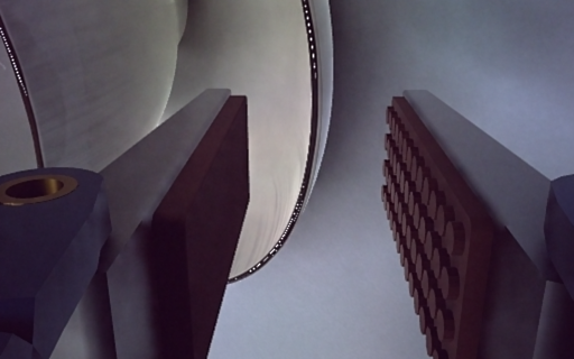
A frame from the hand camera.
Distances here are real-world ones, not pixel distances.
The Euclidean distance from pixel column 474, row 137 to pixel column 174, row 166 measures 0.037 meters.
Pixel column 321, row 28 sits 0.115 meters from the camera.
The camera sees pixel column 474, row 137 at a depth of 0.072 meters.
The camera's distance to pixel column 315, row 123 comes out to 0.123 meters.
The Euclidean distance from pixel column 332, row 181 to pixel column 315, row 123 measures 0.059 meters.
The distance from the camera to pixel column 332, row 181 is 0.180 meters.
